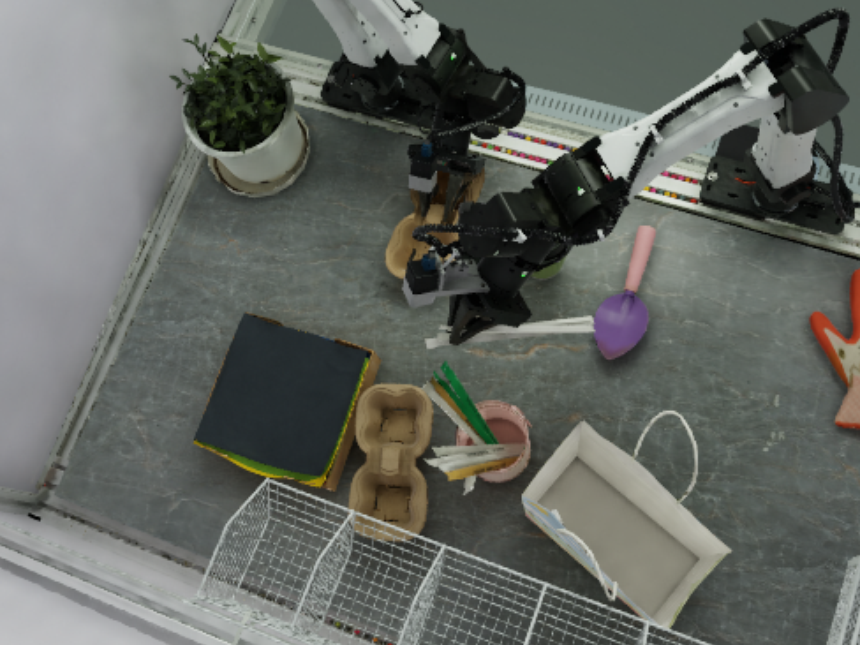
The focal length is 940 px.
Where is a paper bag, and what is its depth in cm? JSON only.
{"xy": [594, 529], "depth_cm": 126.1}
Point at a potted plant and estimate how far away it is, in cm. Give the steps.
Location: (251, 104)
Endpoints: (219, 35), (260, 183)
Apparent span = sqrt((260 - 219)**2 + (183 - 35)**2) = 154 px
Real span ~ 23.2 cm
Depth = focal length * real span / apparent span = 940 * 23.2 / 154 = 141.6 cm
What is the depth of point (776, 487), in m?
1.244
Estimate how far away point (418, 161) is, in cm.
124.6
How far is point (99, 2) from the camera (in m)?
1.269
